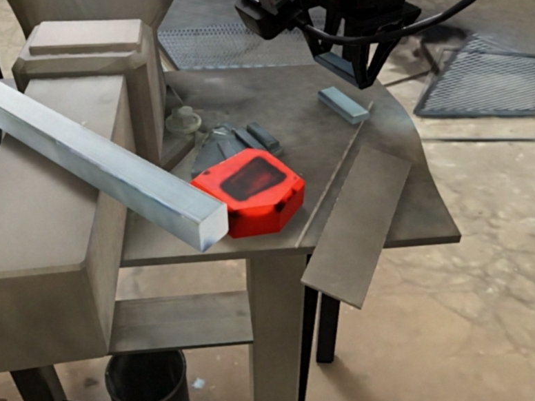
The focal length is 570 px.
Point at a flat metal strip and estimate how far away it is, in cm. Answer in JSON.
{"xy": [358, 221], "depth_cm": 42.5}
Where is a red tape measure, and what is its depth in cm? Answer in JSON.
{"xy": [266, 180], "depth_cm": 42.5}
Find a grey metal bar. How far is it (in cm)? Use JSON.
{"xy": [188, 208], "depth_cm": 26.1}
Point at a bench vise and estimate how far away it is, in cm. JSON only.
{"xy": [91, 1], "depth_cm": 44.3}
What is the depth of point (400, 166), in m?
0.477
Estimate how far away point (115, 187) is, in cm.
28.8
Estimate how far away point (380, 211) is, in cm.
43.4
